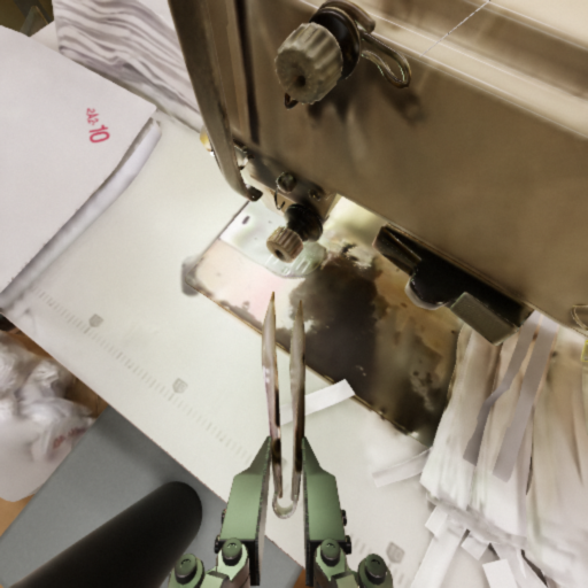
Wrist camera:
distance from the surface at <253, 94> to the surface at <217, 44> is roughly 0.02 meters
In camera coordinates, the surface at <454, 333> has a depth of 0.25 meters.
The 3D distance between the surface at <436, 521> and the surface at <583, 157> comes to 0.24 meters.
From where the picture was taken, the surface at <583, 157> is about 0.06 meters away.
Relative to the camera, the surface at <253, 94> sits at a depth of 0.11 meters.
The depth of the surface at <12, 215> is 0.28 meters.
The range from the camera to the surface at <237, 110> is 0.12 meters.
